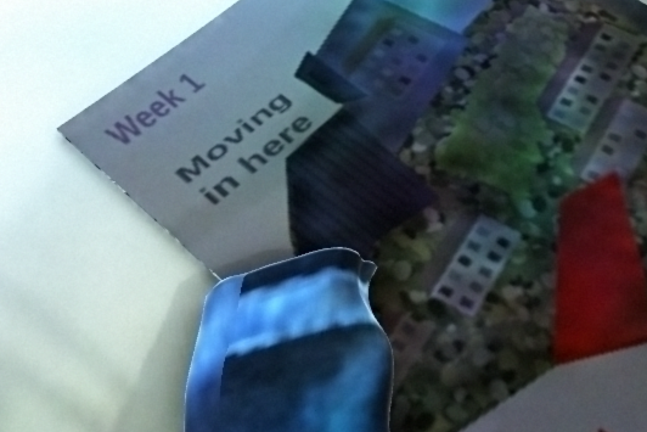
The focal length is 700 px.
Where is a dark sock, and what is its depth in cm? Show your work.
Pixel: (303, 362)
Edges: (185, 418), (390, 406)
Size in the image = √((390 - 185)² + (418 - 406)²) = 205 px
True size ≈ 5.7 cm
Depth = focal length × true size / size in the image = 700 × 5.7 / 205 = 19.5 cm
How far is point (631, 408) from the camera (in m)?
0.219
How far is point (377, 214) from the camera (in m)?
0.251
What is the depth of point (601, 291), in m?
0.237
